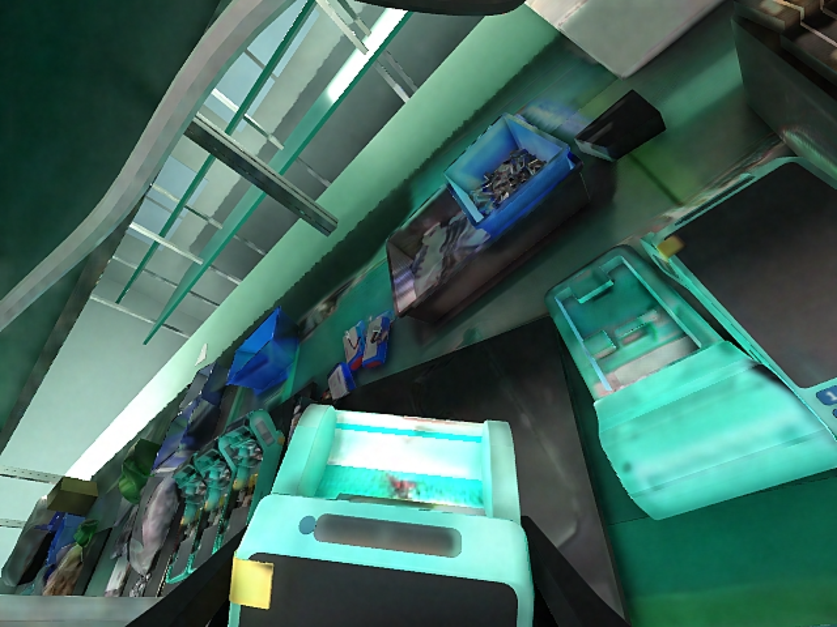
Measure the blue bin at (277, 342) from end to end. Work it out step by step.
Actual size ≈ 16.1 cm
Opposite edges: (236, 385), (295, 323)
Apparent size = sqrt((295 - 236)^2 + (385 - 323)^2) = 86 px
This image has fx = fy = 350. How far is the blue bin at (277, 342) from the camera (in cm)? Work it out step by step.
Depth = focal length * actual size / apparent size = 350 * 16.1 / 86 = 65.5 cm
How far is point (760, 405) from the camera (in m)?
0.14
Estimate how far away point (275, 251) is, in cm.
127.4
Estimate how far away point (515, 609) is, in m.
0.08
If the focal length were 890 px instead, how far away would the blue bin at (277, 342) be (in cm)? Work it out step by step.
Depth = focal length * actual size / apparent size = 890 * 16.1 / 86 = 166.6 cm
